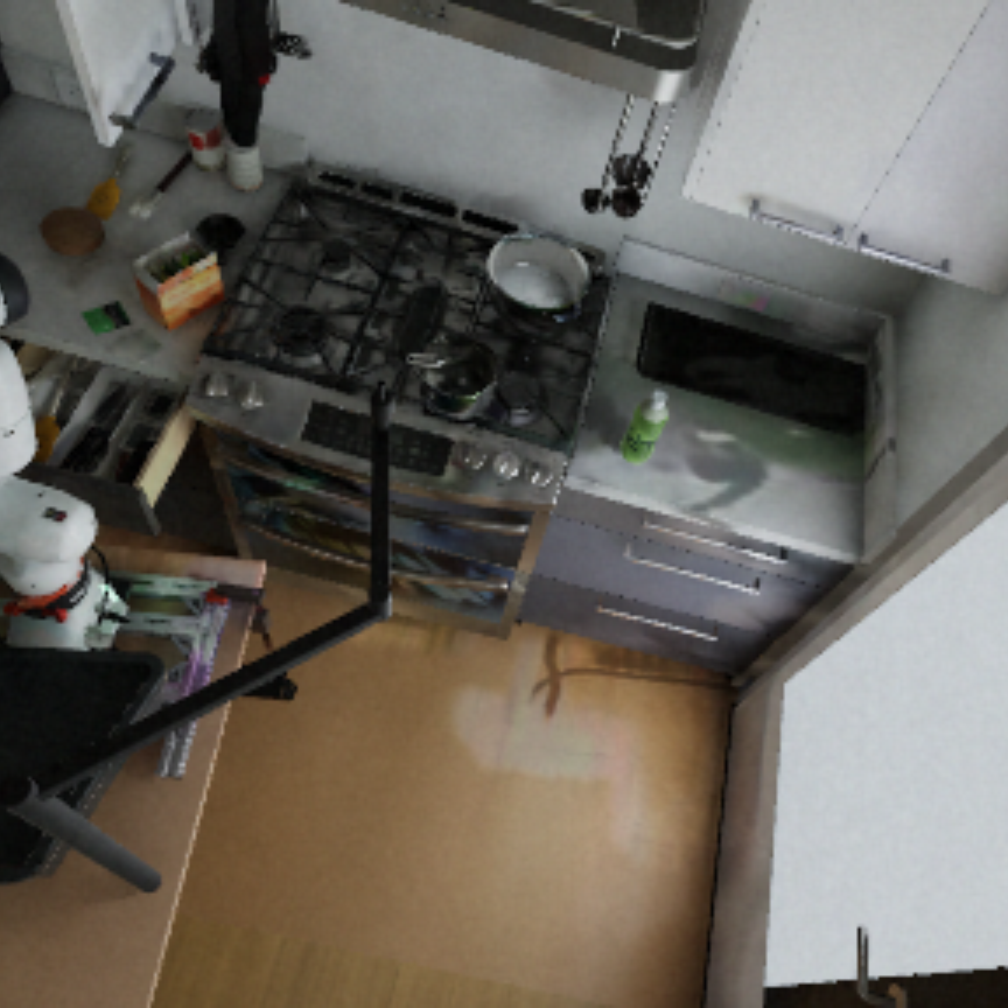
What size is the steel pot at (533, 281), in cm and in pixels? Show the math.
Actual span ≈ 22.1 cm
Edge pixels: (490, 281), (588, 281)
Apparent span = 588 - 490 = 98 px
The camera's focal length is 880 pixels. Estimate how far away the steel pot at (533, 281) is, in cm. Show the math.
Distance = focal length * actual span / apparent span = 880 * 22.1 / 98 = 198.4 cm
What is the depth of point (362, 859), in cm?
220.3
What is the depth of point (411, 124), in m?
1.94
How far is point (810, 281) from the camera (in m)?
2.11
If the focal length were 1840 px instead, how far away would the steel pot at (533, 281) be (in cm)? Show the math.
Distance = focal length * actual span / apparent span = 1840 * 22.1 / 98 = 414.9 cm
